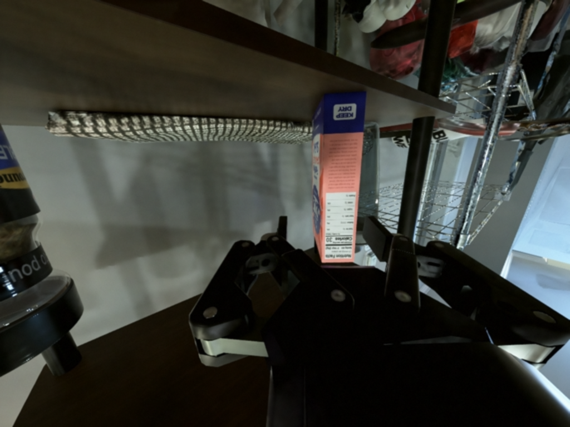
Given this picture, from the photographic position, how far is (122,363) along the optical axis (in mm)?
273

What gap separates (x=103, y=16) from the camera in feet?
0.215

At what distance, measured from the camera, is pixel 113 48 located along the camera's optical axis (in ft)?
0.274

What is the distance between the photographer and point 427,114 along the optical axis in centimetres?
26.7

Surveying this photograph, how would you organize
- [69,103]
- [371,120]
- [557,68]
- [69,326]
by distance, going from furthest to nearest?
1. [557,68]
2. [371,120]
3. [69,103]
4. [69,326]

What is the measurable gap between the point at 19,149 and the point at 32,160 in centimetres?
1.9

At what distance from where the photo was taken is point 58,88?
0.123 metres

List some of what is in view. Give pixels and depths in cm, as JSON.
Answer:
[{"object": "pink sugar box", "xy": [331, 135], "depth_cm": 16.5}]

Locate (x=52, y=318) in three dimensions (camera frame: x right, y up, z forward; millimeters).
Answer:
(-110, -49, 86)

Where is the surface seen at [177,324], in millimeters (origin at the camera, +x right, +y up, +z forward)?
(-195, -204, 332)

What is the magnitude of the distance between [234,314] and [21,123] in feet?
1.156

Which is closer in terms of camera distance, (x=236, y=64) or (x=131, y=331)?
(x=236, y=64)

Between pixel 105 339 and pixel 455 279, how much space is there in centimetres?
48.8

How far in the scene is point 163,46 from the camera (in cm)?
8.4

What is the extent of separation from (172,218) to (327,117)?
1.403 feet

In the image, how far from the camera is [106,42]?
7.9cm

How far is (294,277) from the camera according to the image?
100 millimetres

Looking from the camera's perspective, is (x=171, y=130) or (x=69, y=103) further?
(x=171, y=130)
